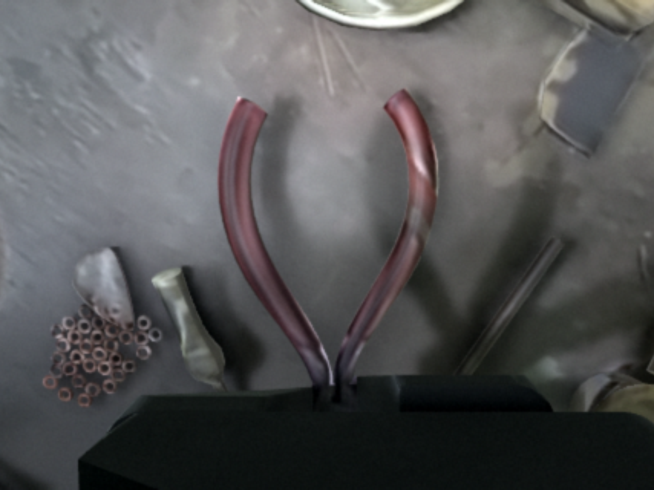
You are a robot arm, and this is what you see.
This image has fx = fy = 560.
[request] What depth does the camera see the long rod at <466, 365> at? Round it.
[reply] The camera is 7 in from the long rod at <466, 365>.
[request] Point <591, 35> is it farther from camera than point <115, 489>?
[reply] yes
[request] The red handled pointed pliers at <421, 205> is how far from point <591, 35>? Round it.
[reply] Best guess: 3 in.
